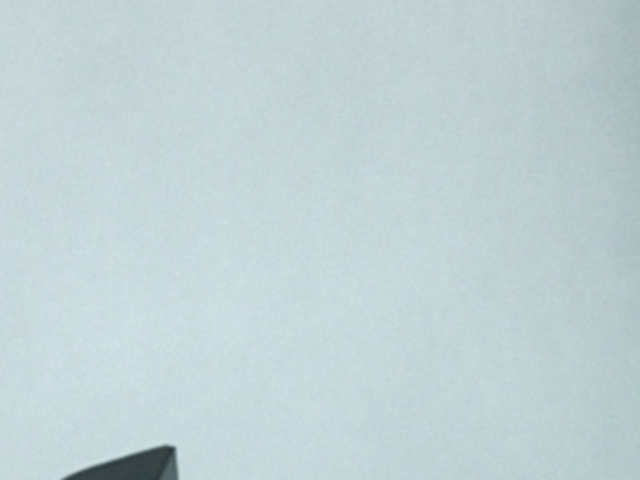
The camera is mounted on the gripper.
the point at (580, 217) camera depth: 24.9 centimetres
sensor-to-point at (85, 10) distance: 25.5 centimetres
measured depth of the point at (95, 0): 25.6 centimetres
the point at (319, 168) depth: 24.9 centimetres
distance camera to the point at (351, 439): 23.6 centimetres
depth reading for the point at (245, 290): 24.2 centimetres
